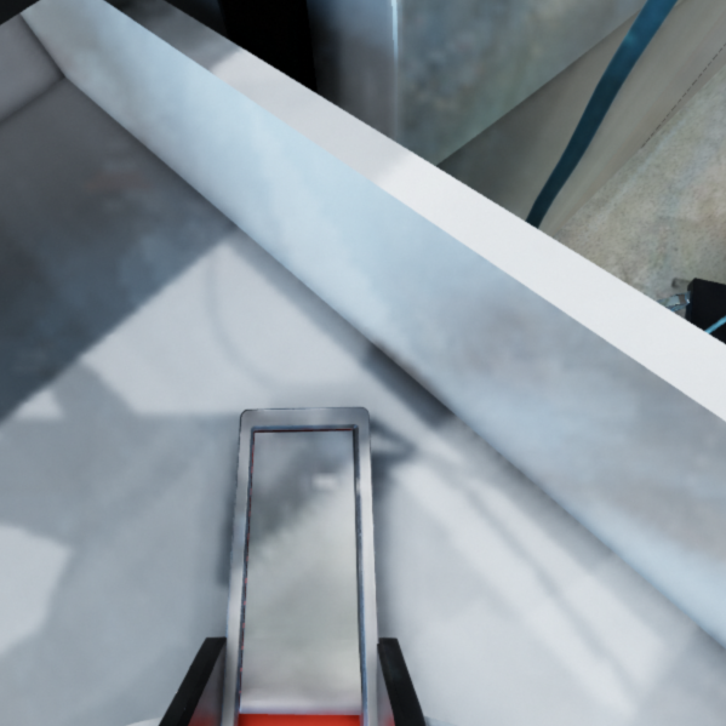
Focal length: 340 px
What is the depth separation between point (642, 456) and point (50, 647), the farther of the two?
A) 2 cm
B) 3 cm
C) 5 cm
D) 1 cm
=> B
How far back from the lens is point (199, 399)?
A) 30 cm
B) 15 cm
=> B
What distance separates point (604, 428) from the camera?
A) 6 cm
B) 8 cm
C) 12 cm
=> B
I want to know how far point (475, 359) is from the camera.
A) 10 cm
B) 7 cm
=> A
What depth does the camera see point (252, 451) at?
A) 24 cm
B) 6 cm
C) 12 cm
=> C
In this picture, how far from the camera is point (70, 86)?
A) 33 cm
B) 15 cm
C) 48 cm
D) 23 cm
=> D
